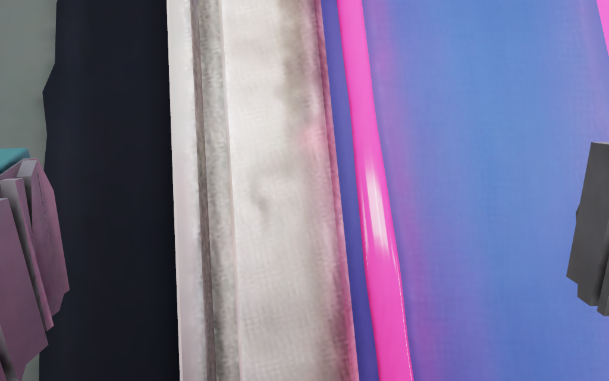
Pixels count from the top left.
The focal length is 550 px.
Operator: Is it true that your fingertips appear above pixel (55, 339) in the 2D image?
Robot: yes
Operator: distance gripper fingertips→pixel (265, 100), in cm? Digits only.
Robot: 7.1
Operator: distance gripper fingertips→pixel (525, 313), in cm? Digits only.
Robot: 9.9
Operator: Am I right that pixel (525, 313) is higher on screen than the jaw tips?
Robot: no
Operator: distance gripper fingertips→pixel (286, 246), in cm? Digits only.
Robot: 5.7
